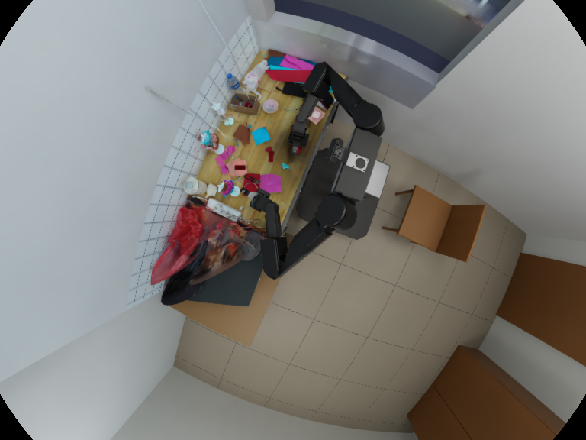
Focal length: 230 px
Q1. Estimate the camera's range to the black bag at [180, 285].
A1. 1.37m

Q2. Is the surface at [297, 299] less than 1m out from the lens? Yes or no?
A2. no

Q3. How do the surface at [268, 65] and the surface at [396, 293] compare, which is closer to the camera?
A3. the surface at [268, 65]

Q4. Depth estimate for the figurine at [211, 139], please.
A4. 1.14m

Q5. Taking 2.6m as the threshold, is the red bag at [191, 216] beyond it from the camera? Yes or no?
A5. no

